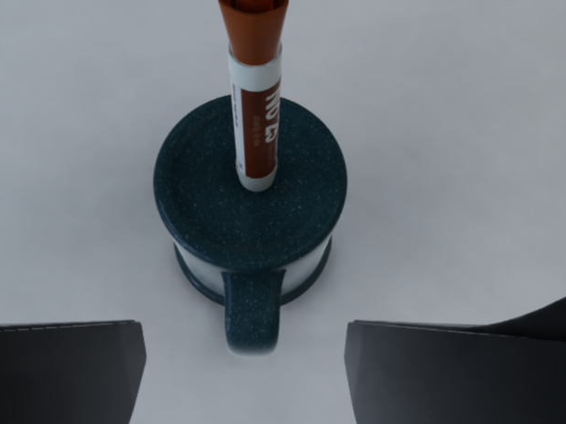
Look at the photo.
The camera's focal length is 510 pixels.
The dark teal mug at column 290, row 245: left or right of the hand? Right.
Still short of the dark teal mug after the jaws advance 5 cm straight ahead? Yes.
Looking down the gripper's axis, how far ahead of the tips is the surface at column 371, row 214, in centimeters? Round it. 21 cm.
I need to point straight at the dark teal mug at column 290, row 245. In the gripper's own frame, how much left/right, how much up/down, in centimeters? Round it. 2 cm right / 5 cm down.
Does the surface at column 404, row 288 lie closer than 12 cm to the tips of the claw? No.
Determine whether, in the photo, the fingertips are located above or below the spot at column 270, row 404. Above.
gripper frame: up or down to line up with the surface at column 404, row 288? Down.
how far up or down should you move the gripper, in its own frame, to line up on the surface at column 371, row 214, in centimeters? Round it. 9 cm down.
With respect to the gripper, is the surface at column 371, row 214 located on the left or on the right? Right.
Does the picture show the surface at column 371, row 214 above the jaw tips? Yes.
